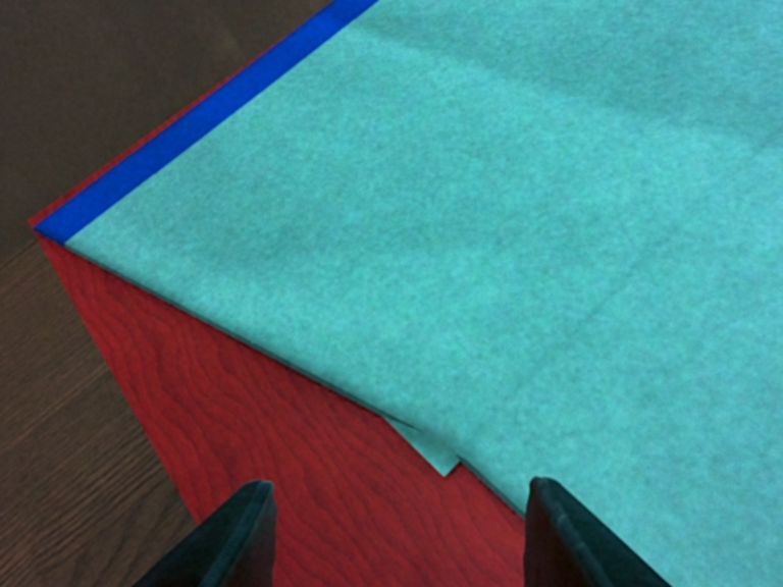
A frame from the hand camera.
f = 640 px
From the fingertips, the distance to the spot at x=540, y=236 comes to 143 millimetres.
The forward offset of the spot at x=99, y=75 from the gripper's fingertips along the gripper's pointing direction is 379 millimetres.
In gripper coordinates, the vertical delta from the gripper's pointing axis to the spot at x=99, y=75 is 33 millimetres up.
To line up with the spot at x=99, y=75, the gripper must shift left.
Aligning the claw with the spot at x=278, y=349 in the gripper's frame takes 42 millimetres left and 38 millimetres down.
